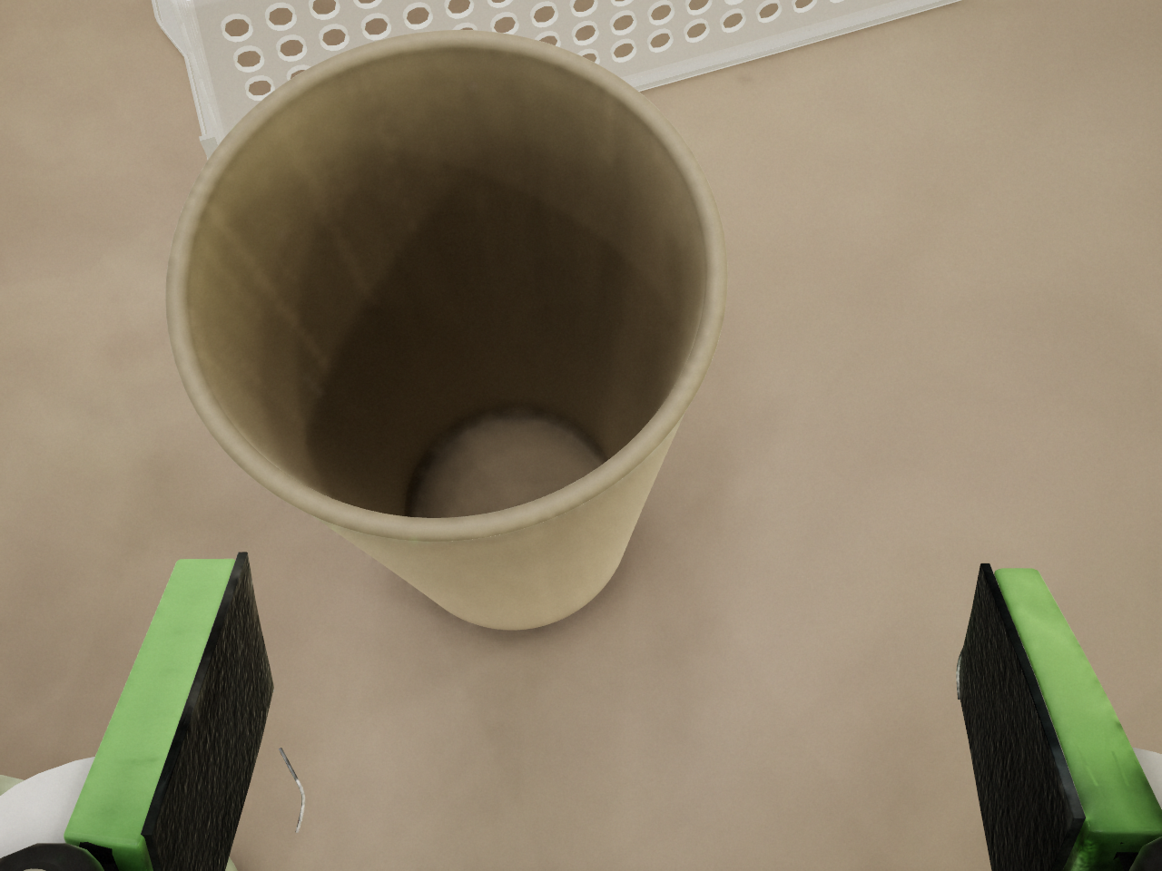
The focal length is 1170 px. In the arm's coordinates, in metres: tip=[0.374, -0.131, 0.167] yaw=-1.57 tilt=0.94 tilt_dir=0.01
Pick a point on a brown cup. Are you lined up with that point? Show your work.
Brown cup: at (389, 237)
Spot straight below the gripper: (603, 692)
Gap right in the image ≈ -0.045 m
Gap up in the image ≈ 0.082 m
Image right, in the arm's axes = (cos(yaw), sin(yaw)) = (cos(-1.57), sin(-1.57)) = (0.001, -1.000)
Image up, in the arm's axes = (-sin(yaw), cos(yaw)) = (1.000, 0.001)
Move = gap right × image right + gap up × image up = -0.045 × (0.001, -1.000) + 0.082 × (1.000, 0.001) = (0.082, 0.045) m
New position = tip + move = (0.374, -0.131) + (0.082, 0.045) = (0.456, -0.086) m
Distance to move = √(0.082² + 0.045²) = 0.094 m
Lined up (within 0.02 m)? 0.094 ≥ 0.02, so no
